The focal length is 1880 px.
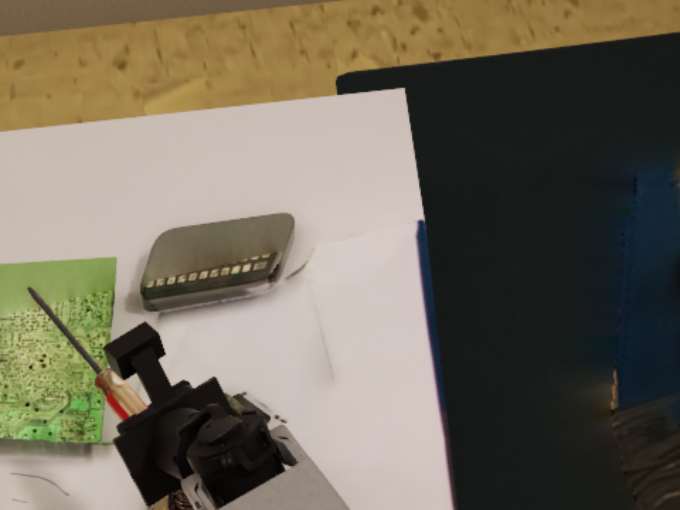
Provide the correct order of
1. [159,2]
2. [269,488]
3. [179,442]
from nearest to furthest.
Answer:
1. [269,488]
2. [179,442]
3. [159,2]

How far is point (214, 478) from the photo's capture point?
56.20 inches

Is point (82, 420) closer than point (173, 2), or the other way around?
point (82, 420)

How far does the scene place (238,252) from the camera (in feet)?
6.139

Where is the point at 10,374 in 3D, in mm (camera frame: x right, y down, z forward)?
(-311, 113, 1769)

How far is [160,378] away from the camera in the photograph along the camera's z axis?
5.023 ft

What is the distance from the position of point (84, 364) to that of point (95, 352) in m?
0.016

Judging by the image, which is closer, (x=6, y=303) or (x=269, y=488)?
(x=269, y=488)

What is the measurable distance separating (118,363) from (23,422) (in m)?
0.274

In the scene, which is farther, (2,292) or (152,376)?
(2,292)

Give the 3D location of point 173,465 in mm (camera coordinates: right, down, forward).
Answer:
(-134, 169, 1507)

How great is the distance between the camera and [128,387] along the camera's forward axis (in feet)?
5.424

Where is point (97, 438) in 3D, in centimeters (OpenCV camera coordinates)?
(-22.7, 17.2, 175.3)

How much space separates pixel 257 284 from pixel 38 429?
0.870ft

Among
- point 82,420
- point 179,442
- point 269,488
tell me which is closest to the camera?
point 269,488

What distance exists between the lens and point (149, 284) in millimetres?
1849

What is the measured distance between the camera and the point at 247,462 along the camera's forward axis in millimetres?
1419

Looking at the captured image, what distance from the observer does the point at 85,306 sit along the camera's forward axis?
1.794 m

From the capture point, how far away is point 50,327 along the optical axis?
1.785 meters

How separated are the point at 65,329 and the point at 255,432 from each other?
0.336 meters

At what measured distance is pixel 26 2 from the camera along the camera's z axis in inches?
110.93

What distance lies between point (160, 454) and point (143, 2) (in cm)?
144.3

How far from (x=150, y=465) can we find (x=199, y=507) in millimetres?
136
